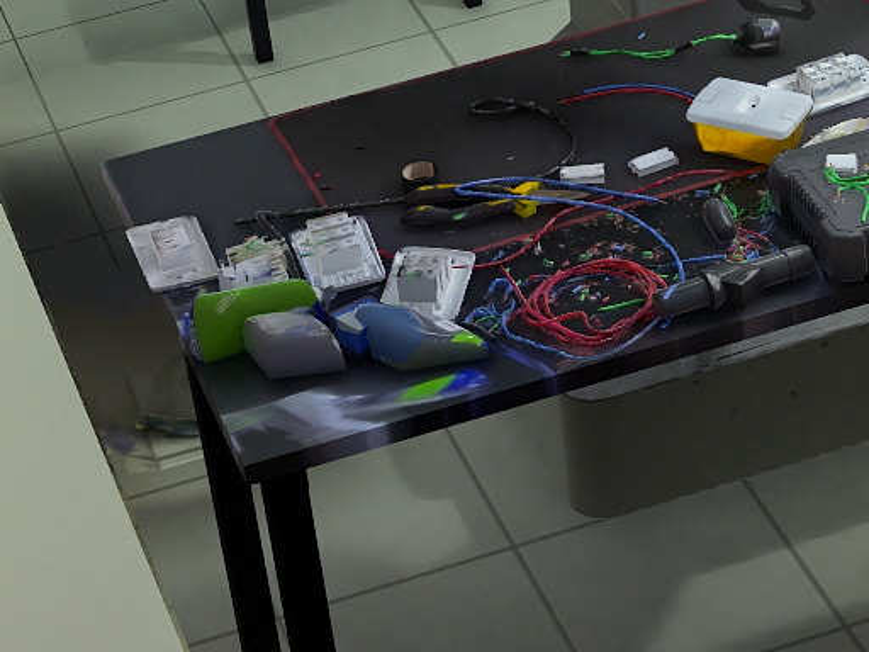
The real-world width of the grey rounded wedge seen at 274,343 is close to 0.06 m.
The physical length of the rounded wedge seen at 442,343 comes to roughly 0.11 m.
